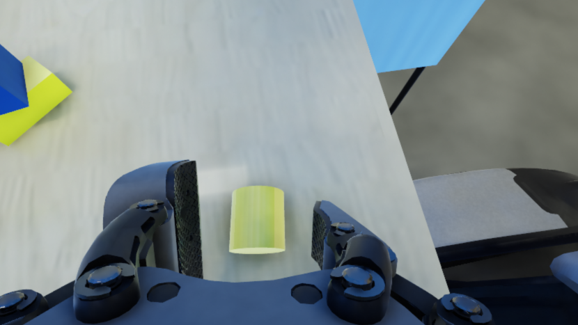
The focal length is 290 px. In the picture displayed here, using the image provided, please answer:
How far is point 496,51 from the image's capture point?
121.4 centimetres

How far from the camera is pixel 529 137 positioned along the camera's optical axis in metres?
1.065

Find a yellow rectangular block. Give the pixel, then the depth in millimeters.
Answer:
(46, 84), 179 millimeters

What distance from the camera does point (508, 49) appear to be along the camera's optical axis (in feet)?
4.000

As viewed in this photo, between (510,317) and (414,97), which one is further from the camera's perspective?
(414,97)

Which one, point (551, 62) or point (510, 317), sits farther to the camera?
point (551, 62)

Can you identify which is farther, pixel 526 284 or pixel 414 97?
pixel 414 97

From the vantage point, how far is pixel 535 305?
0.477 m

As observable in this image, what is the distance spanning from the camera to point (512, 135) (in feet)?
3.496

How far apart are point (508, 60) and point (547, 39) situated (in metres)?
0.221

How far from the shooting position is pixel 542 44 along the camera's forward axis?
1.237 metres

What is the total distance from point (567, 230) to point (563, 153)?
66.7 centimetres

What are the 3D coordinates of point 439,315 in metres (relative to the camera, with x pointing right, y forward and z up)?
(0.031, 0.061, -0.032)

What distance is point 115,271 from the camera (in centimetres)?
4.8

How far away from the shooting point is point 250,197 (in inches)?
5.71

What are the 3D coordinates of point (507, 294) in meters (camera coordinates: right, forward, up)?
(0.359, 0.492, -0.218)

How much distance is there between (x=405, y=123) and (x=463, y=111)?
0.227m

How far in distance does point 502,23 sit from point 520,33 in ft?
0.271
